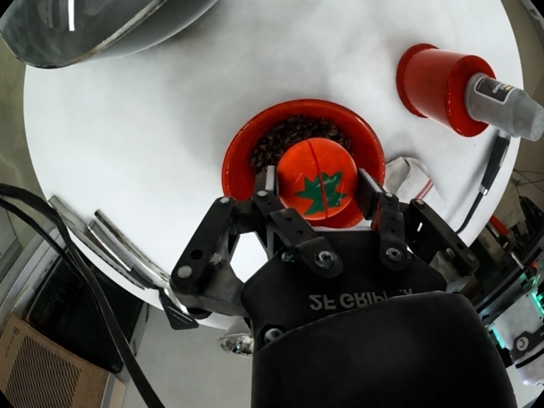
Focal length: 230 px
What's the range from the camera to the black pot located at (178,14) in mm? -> 111
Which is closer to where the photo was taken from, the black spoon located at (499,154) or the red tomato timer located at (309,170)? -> red tomato timer
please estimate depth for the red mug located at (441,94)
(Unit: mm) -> 138
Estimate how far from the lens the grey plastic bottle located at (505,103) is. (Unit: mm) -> 88
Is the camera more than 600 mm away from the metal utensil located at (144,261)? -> no
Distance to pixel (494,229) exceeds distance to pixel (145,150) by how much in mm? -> 78
